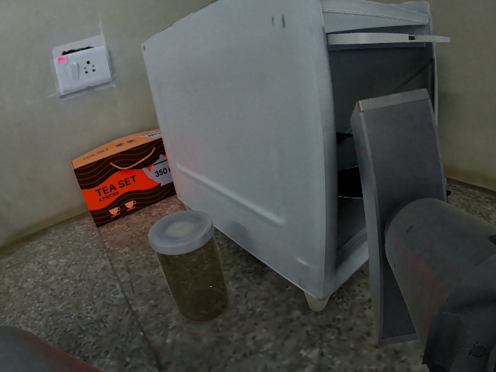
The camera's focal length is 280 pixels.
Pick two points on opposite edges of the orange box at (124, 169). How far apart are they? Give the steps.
Real size: about 16.7 cm
Edge pixels: (112, 141), (141, 209)
Size in the image = sqrt((141 - 112)^2 + (209 - 141)^2) = 74 px
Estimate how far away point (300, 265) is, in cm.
26.1
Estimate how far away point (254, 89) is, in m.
0.238
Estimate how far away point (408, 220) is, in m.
0.097
